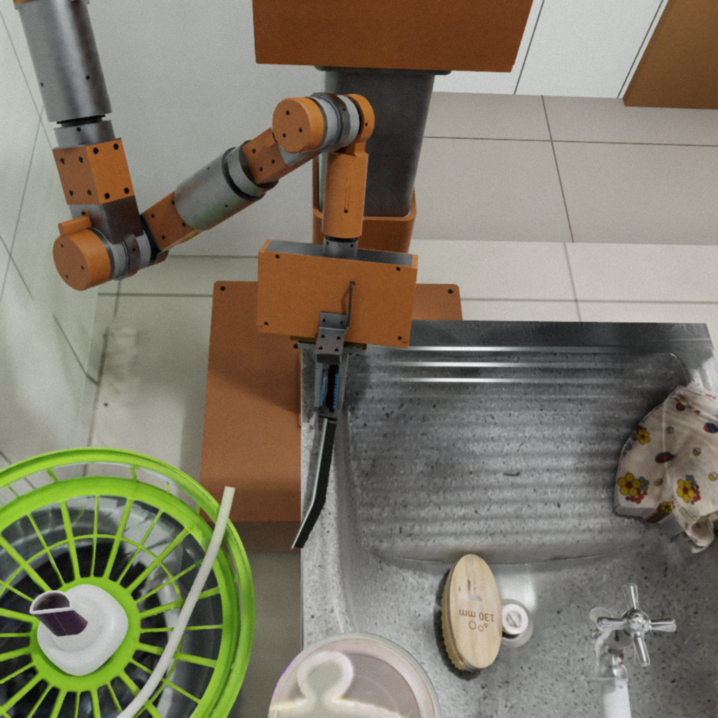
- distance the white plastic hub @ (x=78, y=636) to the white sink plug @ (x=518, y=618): 54 cm
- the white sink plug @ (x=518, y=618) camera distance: 94 cm
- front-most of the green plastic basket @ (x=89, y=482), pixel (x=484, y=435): pixel (x=484, y=435)
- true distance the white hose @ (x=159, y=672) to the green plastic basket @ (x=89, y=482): 28 cm
